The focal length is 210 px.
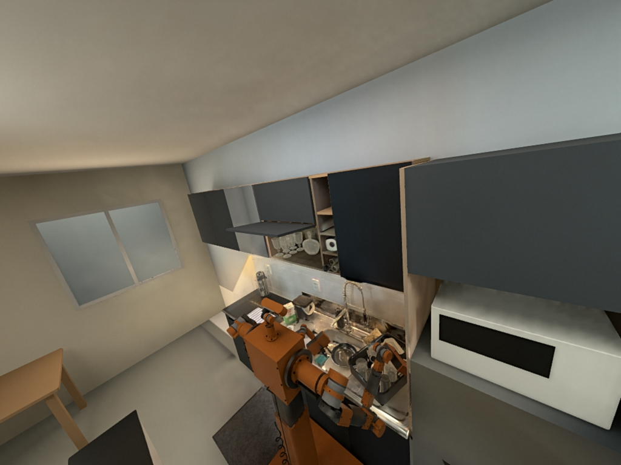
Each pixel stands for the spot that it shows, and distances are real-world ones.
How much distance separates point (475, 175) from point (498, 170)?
1.84 inches

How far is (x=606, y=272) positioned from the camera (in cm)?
48.0

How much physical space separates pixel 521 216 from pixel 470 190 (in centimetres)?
13.2

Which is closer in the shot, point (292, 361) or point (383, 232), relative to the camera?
point (292, 361)

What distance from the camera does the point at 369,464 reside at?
138.9 centimetres

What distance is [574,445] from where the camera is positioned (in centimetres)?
62.0

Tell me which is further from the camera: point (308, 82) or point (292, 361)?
point (308, 82)

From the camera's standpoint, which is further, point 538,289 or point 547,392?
point 547,392

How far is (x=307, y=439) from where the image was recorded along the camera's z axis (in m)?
1.193

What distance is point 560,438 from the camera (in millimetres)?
637

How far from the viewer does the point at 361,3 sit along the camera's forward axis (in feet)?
1.912

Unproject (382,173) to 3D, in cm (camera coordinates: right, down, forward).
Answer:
(33.2, -27.1, 95.3)

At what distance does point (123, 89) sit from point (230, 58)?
1.529ft

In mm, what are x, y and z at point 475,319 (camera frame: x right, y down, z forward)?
(589, 312, 742)

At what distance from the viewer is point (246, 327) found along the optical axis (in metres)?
1.211

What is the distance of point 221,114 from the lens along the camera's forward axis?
128.1cm

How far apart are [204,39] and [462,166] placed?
0.842m
